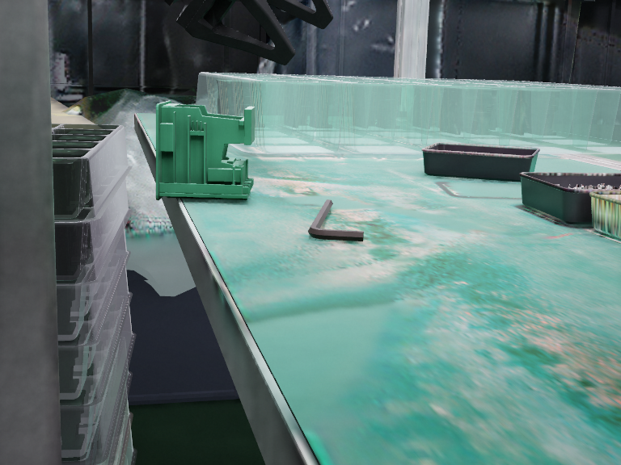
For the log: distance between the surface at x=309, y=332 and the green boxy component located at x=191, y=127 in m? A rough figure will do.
0.28 m or so.
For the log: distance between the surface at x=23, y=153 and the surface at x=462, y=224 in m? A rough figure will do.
0.26 m or so.
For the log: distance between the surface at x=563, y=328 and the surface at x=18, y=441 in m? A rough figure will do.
0.21 m or so.
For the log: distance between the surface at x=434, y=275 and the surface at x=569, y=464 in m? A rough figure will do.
0.18 m or so.
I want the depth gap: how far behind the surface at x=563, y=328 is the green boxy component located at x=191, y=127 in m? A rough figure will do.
It's 0.23 m deeper.
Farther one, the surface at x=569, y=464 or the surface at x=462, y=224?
The surface at x=462, y=224.
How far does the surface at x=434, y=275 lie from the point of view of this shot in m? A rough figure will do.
About 0.37 m.
